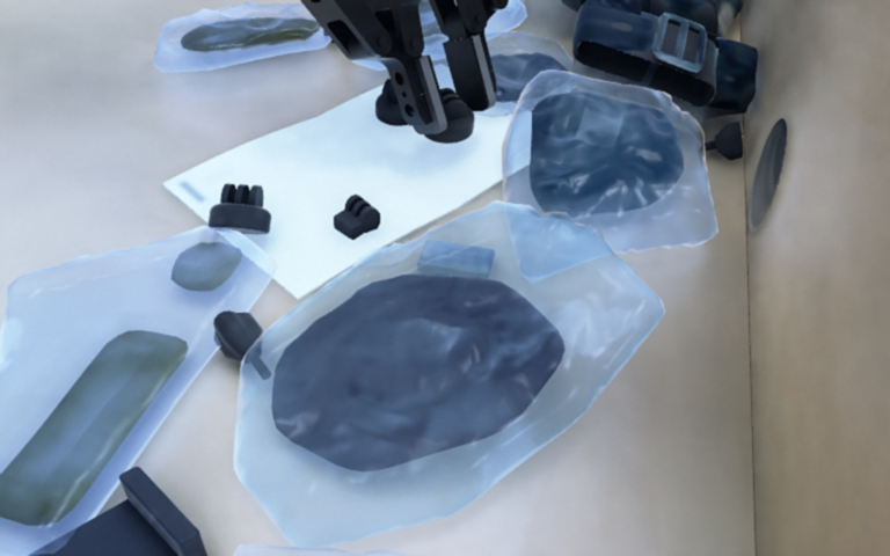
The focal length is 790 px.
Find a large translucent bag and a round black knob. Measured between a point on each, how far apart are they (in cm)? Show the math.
Large translucent bag: at (367, 379), depth ≈ 28.6 cm
Round black knob: at (231, 209), depth ≈ 34.7 cm
Offset in the image plane ≈ 9.5 cm
Depth offset = 34.7 − 28.6 = 6.1 cm
Distance = √(offset in the image plane² + depth offset²) = √(9.5² + 6.1²) = 11.3 cm
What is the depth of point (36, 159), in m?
0.41
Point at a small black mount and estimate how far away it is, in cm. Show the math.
Position in the image: (349, 218)
Edge pixels: (345, 235), (370, 204)
Apparent size = √((370 − 345)² + (235 − 204)²) = 40 px
True size ≈ 1.9 cm
Distance = focal length × true size / apparent size = 790 × 1.9 / 40 = 37.5 cm
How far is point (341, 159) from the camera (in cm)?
41.9
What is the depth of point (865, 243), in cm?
23.0
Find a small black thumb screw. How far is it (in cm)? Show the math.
Position in the image: (233, 334)
Edge pixels: (215, 318), (251, 345)
Apparent size = √((251 − 215)² + (345 − 318)²) = 45 px
True size ≈ 1.8 cm
Distance = focal length × true size / apparent size = 790 × 1.8 / 45 = 31.6 cm
